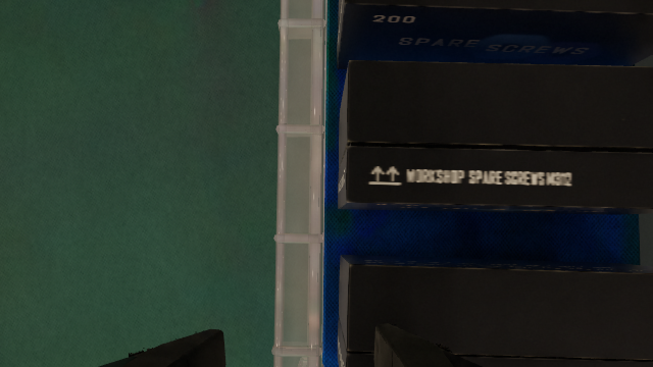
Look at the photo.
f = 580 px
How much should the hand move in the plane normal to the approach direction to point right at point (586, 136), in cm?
The gripper should go 10.4 cm right and 3.4 cm up.
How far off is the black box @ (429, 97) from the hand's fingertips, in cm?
10.6 cm in a straight line.
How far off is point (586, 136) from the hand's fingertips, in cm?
13.4 cm in a straight line.
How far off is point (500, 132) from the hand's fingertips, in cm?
11.2 cm in a straight line.
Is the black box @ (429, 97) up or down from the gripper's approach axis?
Move up.
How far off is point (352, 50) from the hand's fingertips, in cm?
15.9 cm in a straight line.
